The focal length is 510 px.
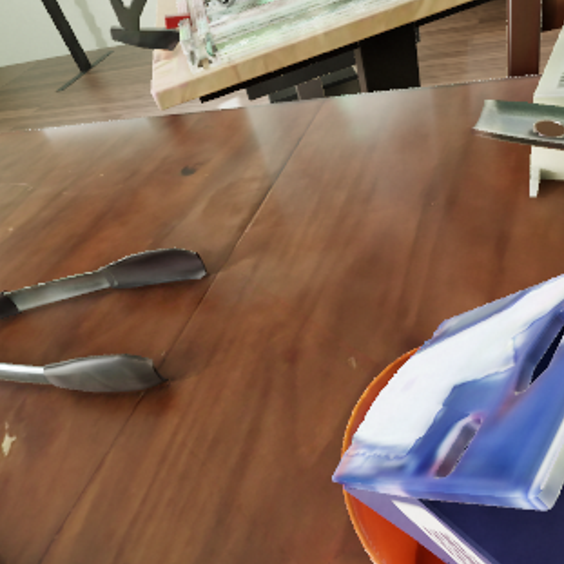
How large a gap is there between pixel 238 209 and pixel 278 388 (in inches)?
6.90

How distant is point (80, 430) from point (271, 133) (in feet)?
1.009

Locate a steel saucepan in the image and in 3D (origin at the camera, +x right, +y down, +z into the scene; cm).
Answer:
(557, 129), at (10.3, -5.7, 18.7)

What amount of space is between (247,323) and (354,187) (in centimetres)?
13.7

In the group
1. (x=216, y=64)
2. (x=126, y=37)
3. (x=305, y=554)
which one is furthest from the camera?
(x=126, y=37)

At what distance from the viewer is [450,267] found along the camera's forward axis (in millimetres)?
284

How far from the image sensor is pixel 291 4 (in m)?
0.578

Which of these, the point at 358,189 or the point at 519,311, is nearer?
the point at 519,311

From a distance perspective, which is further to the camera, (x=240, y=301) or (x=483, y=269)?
(x=240, y=301)

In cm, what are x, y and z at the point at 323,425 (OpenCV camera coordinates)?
(2.0, 6.7, 23.6)

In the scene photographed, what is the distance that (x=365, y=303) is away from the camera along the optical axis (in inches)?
11.14

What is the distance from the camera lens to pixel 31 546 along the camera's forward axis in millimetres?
235

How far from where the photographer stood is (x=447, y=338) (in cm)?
13.2

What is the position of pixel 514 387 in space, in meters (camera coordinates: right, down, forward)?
(0.040, 0.018, 0.087)

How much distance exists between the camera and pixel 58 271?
0.401m

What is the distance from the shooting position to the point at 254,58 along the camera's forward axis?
597 mm

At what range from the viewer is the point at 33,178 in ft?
1.813

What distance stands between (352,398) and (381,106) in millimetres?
298
